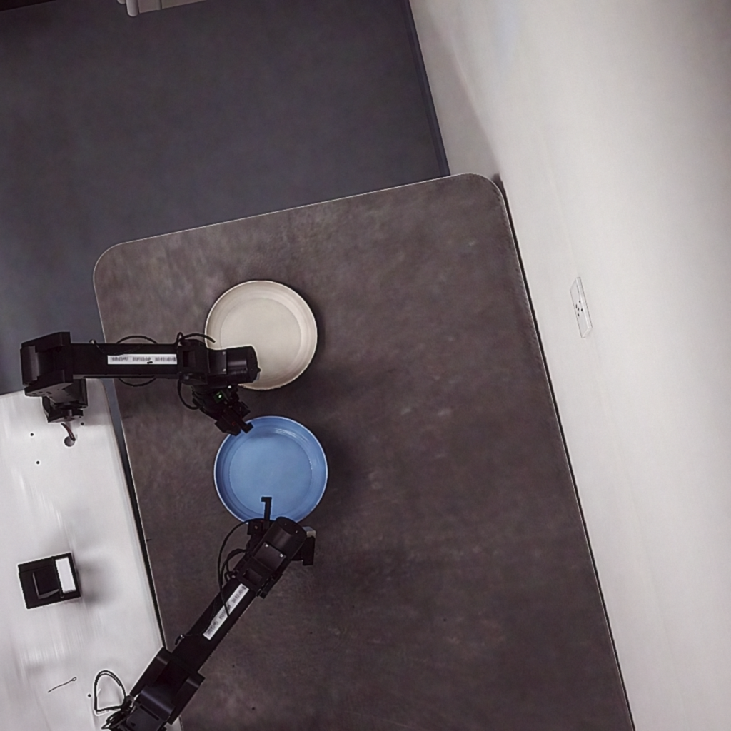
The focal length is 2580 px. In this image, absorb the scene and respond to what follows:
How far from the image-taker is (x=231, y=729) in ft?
14.759

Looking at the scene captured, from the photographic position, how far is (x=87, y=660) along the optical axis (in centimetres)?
450.0

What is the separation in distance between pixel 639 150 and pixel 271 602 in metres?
1.392

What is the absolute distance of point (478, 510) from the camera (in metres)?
4.586

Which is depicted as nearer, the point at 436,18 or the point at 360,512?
the point at 360,512

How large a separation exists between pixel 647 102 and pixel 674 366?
0.394m

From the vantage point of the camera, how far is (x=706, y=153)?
3095mm

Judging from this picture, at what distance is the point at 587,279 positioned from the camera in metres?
4.065

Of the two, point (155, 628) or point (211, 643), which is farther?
point (155, 628)

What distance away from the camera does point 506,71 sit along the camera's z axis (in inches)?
173.38

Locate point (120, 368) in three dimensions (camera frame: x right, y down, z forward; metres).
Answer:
(-0.398, 0.005, 4.189)

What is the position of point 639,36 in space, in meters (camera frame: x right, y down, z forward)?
(0.353, -0.424, 3.322)

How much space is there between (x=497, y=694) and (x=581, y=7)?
140.0 centimetres

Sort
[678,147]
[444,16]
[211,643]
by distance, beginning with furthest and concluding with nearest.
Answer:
[444,16], [211,643], [678,147]

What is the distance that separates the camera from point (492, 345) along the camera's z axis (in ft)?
15.217

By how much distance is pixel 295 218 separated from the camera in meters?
4.660

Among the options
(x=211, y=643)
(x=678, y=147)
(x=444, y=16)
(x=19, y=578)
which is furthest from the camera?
(x=444, y=16)

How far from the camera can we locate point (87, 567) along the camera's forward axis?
4529 mm

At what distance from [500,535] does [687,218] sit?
1.406m

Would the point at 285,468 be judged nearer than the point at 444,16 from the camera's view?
Yes

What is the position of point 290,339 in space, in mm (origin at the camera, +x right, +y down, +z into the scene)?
(-134, -47, 4617)

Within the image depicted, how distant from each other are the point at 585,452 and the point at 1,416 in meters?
1.033

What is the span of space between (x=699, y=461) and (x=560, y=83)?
719 millimetres
